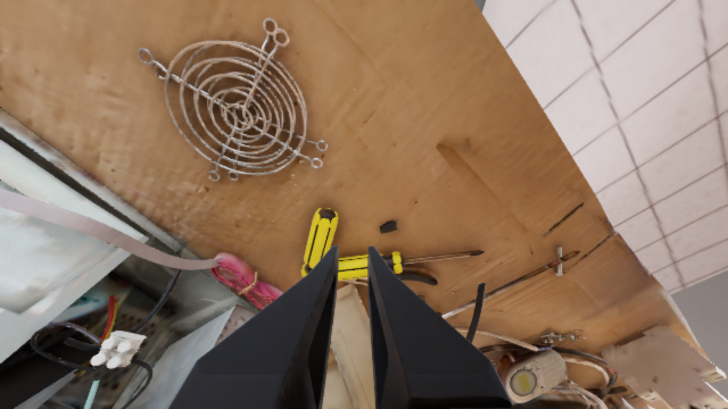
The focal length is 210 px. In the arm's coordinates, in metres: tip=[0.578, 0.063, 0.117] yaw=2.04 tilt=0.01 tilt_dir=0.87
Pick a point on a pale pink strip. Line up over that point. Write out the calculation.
Pale pink strip: pixel (27, 207)
Spot straight below the gripper: (355, 196)
Offset right in the picture ≈ -0.171 m
Offset up in the picture ≈ 0.018 m (measured in the arm's xy plane; from this camera angle, the point appears below the landing spot)
Picture right, in the arm's axes = (cos(yaw), sin(yaw)) = (cos(2.04), sin(2.04)) = (-0.452, 0.892)
Picture up, in the arm's axes = (-sin(yaw), cos(yaw)) = (-0.892, -0.452)
Move = offset right × picture right + offset up × picture up = -0.171 × (-0.452, 0.892) + 0.018 × (-0.892, -0.452) = (0.061, -0.161) m
New position = tip + move = (0.578, 0.063) + (0.061, -0.161) = (0.639, -0.098) m
Length of the move = √(0.061² + (-0.161)²) = 0.172 m
Lined up to begin with (within 0.02 m)? 0.172 ≥ 0.02, so no
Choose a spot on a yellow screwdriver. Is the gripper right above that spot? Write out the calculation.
Yellow screwdriver: pixel (397, 259)
Spot straight below the gripper: (355, 196)
Offset right in the picture ≈ 0.039 m
Offset up in the picture ≈ -0.055 m
Picture right, in the arm's axes = (cos(yaw), sin(yaw)) = (cos(2.04), sin(2.04)) = (-0.452, 0.892)
Picture up, in the arm's axes = (-sin(yaw), cos(yaw)) = (-0.892, -0.452)
Move = offset right × picture right + offset up × picture up = 0.039 × (-0.452, 0.892) + (-0.055) × (-0.892, -0.452) = (0.031, 0.060) m
New position = tip + move = (0.578, 0.063) + (0.031, 0.060) = (0.609, 0.123) m
Length of the move = √(0.031² + 0.060²) = 0.068 m
Lined up (within 0.02 m)? 0.068 ≥ 0.02, so no
